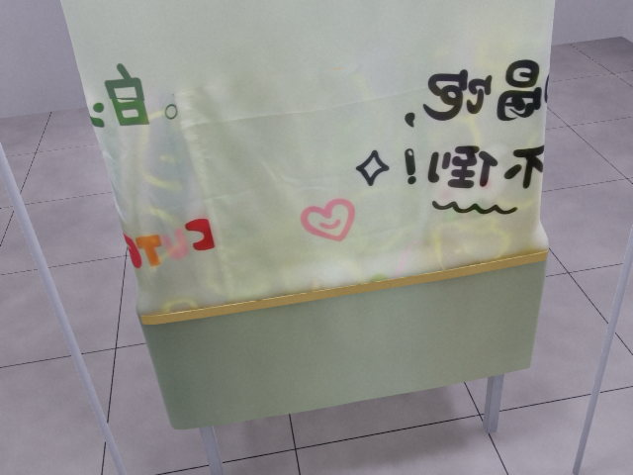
In this image, the depth of the surface at (58, 239) is roughly 3.15m.
Judging by eye, the surface at (98, 385) is 2.37m from the camera.
The surface at (262, 430) sits 2.15m from the camera.
The camera sees the surface at (73, 421) at a depth of 2.24m.
The surface at (1, 347) sits 2.56m from the camera.
Looking through the camera, the surface at (568, 306) is about 2.53m away.
